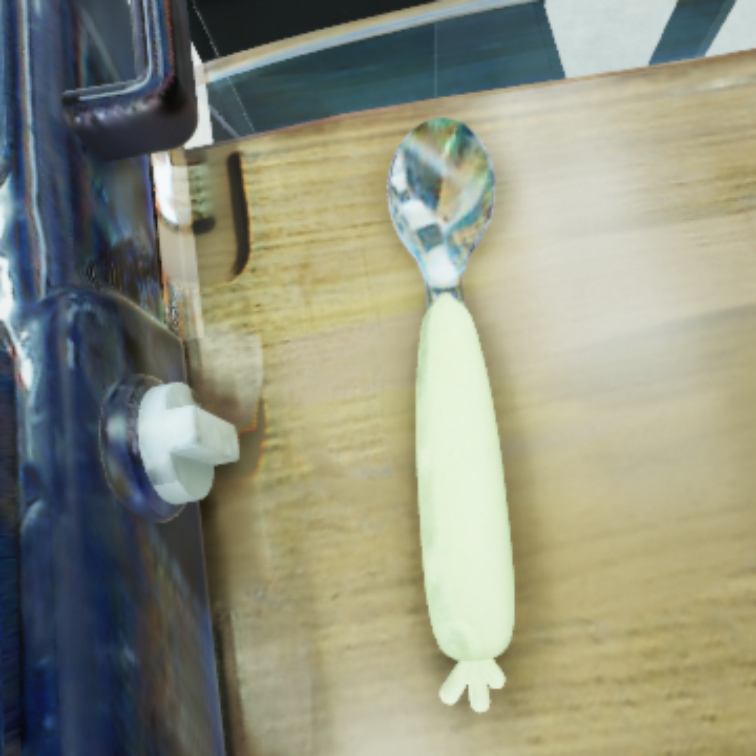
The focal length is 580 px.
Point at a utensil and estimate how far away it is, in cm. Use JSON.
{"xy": [425, 166], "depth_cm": 16.9}
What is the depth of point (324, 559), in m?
0.150
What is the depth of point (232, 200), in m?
0.175
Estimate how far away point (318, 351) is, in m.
0.163
